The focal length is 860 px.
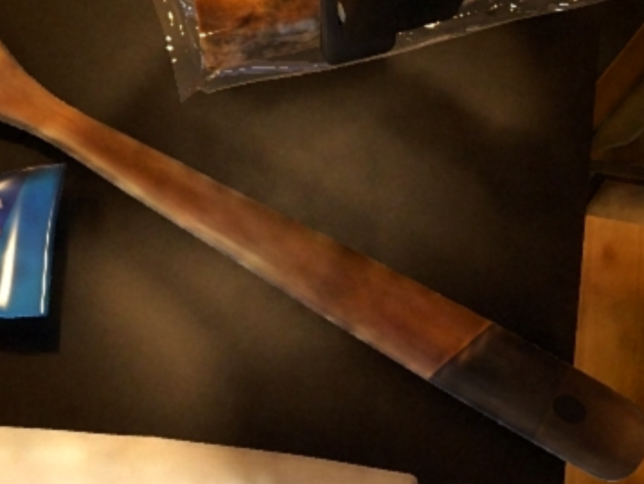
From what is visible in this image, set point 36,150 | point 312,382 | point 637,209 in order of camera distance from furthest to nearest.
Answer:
point 637,209, point 36,150, point 312,382

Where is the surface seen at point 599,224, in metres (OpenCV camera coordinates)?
(0.335, -0.023, 1.090)

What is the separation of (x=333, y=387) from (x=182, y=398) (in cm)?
4.2

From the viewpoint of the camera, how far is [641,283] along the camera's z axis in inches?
41.77

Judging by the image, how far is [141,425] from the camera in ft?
0.78

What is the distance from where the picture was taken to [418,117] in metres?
0.28

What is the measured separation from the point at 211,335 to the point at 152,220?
42 mm

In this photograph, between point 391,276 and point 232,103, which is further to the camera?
point 232,103

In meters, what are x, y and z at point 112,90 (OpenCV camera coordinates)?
(-0.070, -0.051, 0.281)

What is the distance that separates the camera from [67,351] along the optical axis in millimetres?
247

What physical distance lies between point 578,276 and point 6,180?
17.1cm

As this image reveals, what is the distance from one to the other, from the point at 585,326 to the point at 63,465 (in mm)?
901

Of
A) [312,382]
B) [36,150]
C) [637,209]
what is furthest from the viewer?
[637,209]

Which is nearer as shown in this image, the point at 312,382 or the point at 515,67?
the point at 312,382

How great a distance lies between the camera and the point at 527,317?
0.827ft

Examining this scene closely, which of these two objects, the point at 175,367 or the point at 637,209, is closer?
the point at 175,367

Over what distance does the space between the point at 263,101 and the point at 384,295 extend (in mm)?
78

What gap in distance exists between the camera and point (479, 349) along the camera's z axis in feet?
0.79

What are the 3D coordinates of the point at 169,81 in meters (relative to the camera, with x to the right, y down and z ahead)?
(-0.051, -0.053, 0.283)

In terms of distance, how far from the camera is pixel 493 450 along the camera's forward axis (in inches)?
9.37

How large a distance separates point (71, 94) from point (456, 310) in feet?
0.47

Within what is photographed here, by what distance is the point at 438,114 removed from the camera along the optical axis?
0.911 feet

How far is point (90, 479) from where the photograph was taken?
8.54 inches
